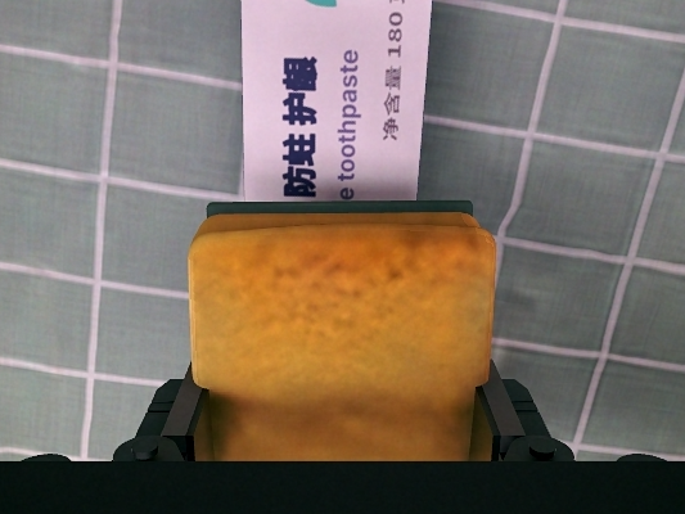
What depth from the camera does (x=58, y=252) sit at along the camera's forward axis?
0.908ft

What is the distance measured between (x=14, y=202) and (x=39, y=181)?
0.012 meters

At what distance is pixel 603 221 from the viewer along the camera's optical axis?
275 mm

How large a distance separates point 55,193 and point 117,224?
0.024m

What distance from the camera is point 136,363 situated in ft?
0.958

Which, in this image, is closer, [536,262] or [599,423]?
[536,262]

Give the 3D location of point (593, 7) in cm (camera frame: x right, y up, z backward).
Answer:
(8.1, 8.1, -25.2)

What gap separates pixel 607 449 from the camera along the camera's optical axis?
30.5cm

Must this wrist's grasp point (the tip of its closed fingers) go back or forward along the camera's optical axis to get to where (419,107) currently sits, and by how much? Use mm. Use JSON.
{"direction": "forward", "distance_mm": 28}

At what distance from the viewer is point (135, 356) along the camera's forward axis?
0.955 feet

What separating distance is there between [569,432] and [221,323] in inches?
7.23

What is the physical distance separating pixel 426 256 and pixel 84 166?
0.148 meters

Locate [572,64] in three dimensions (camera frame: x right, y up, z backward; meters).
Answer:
(0.076, 0.064, -0.258)

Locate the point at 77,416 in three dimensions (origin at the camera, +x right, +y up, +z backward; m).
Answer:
(-0.103, -0.062, -0.300)

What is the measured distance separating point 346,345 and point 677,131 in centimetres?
16.1

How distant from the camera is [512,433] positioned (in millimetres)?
156

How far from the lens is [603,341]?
29.0 cm

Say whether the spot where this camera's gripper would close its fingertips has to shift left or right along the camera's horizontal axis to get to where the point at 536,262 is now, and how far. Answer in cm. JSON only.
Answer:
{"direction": "right", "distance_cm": 7.0}

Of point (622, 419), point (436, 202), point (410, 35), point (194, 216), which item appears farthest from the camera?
point (622, 419)

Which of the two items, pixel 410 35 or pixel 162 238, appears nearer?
pixel 410 35

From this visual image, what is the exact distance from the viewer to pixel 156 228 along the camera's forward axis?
27.4 centimetres

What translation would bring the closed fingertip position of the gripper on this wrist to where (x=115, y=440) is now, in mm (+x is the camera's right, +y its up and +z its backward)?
(-89, -37, -112)

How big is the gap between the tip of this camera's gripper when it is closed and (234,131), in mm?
112

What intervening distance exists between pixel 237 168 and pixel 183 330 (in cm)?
6.5

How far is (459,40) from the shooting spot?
255 mm

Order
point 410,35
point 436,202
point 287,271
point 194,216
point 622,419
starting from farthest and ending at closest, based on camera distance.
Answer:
1. point 622,419
2. point 194,216
3. point 410,35
4. point 436,202
5. point 287,271
